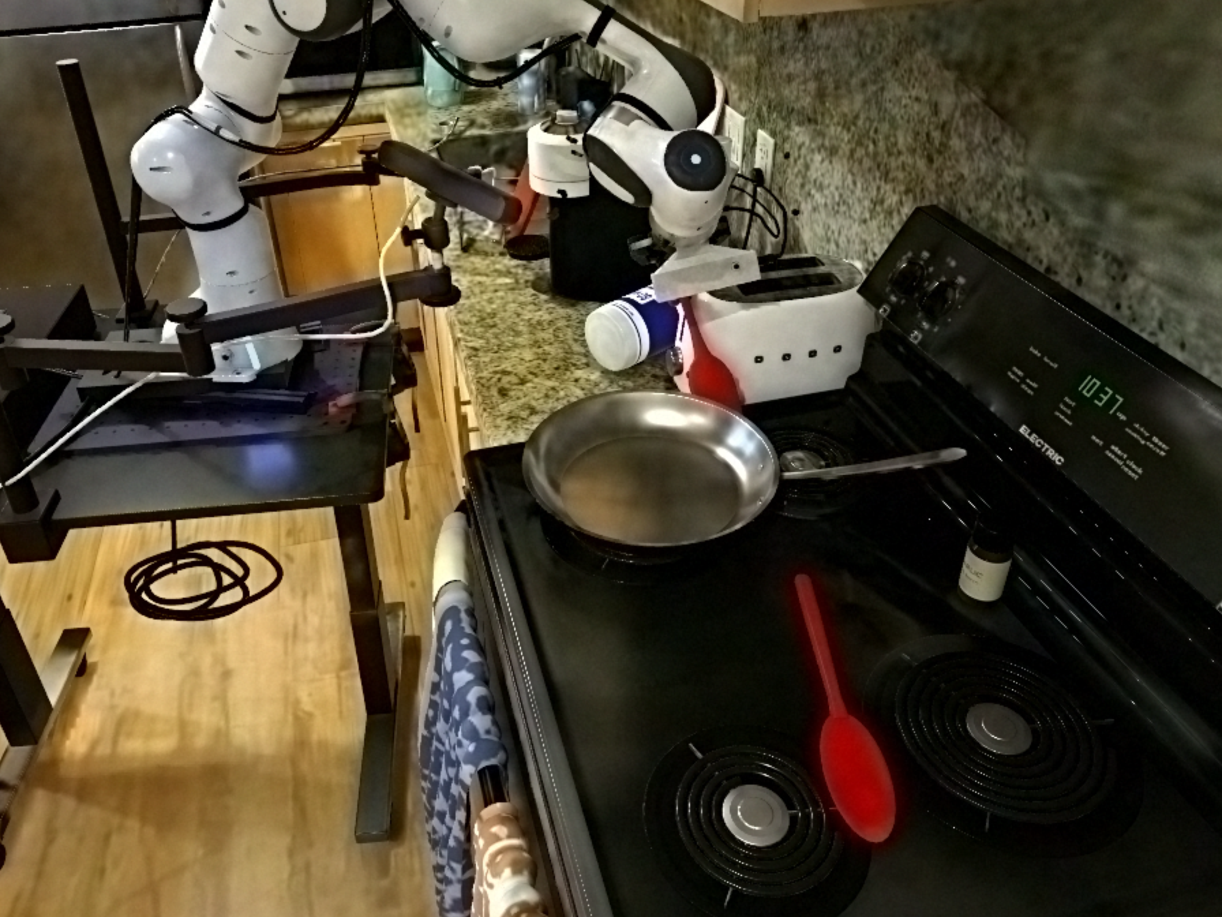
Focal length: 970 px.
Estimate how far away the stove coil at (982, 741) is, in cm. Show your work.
Physical size ~ 17.8 cm
Endpoints: (904, 743), (1100, 738)
Apparent size = sqrt((1100 - 904)**2 + (743 - 738)**2) = 196 px
Depth = focal length * physical size / apparent size = 970 * 17.8 / 196 = 88.1 cm
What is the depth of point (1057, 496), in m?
1.05
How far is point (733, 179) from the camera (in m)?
1.20
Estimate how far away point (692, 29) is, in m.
2.04
